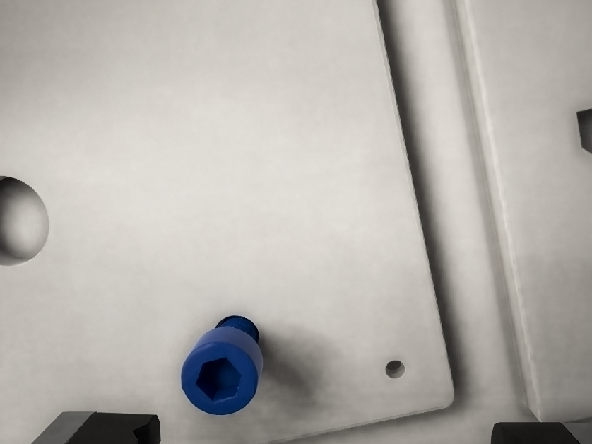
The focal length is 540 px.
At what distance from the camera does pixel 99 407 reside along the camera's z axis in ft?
0.360

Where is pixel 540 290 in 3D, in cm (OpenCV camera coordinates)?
(4.7, 1.3, 10.2)

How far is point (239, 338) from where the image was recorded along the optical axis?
0.091 metres

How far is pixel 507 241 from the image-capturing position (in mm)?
102

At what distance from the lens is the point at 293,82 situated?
99mm

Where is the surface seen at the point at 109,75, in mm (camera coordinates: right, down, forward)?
(-34, -27, 101)

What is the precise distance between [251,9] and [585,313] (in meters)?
0.084

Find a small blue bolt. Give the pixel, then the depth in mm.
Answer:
[223,356], 87 mm

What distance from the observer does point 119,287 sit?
0.106m

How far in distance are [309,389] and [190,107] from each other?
0.193 feet

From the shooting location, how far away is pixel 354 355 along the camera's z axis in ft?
0.348

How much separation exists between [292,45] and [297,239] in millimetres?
35

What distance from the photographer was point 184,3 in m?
0.099

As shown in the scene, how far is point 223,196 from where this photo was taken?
103 millimetres

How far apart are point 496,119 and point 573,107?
0.014 meters
